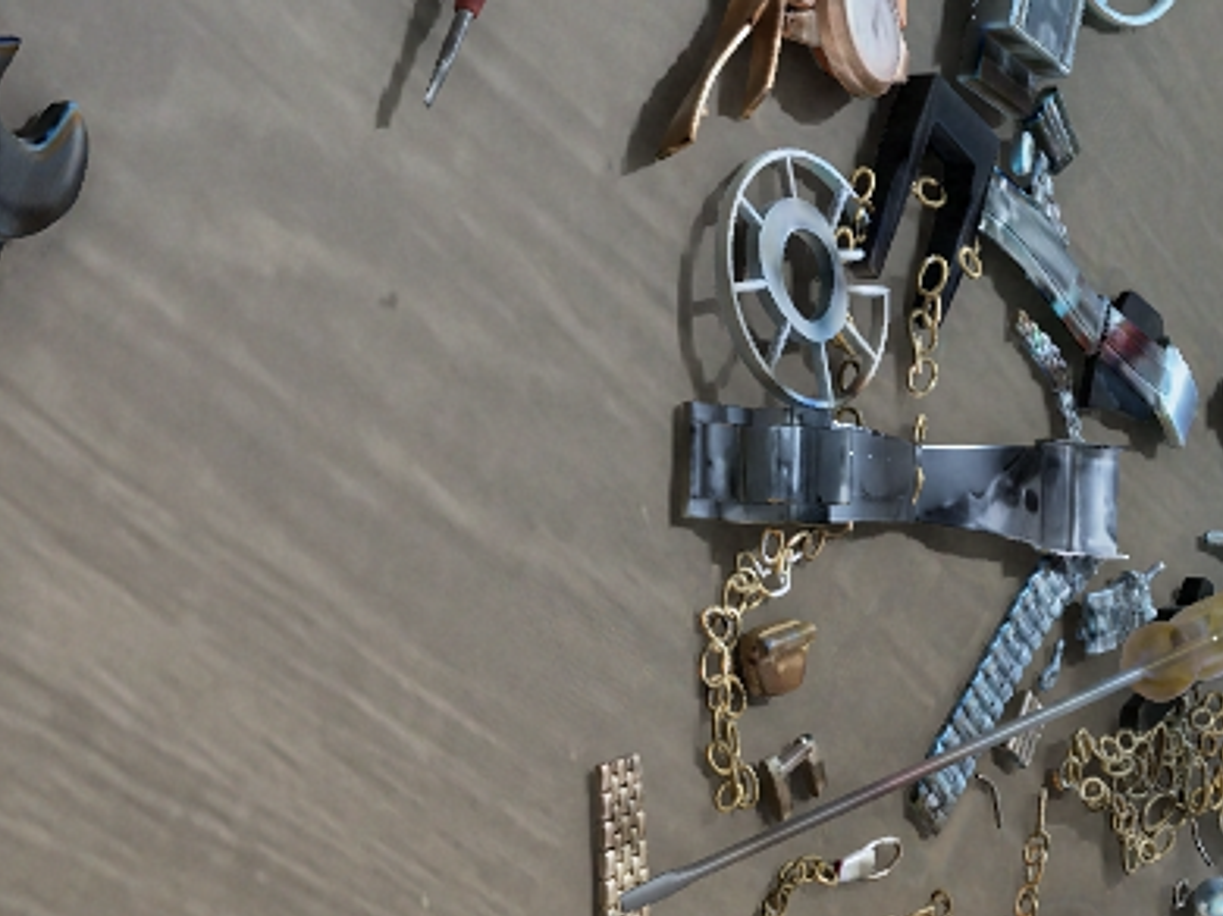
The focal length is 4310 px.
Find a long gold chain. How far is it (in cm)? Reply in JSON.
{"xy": [1074, 770], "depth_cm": 80.6}
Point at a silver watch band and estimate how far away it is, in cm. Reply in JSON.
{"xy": [791, 447], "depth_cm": 72.5}
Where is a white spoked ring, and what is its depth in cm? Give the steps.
Location: (813, 224)
Endpoints: (757, 156), (838, 407)
Size in the image = √((838 - 757)² + (407 - 156)²) = 264 px
Physical size ≈ 4.5 cm
Depth = focal length · physical size / size in the image = 4310 · 4.5 / 264 = 73.5 cm
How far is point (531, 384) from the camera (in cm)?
69.4
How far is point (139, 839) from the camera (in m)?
0.63
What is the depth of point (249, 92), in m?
0.65
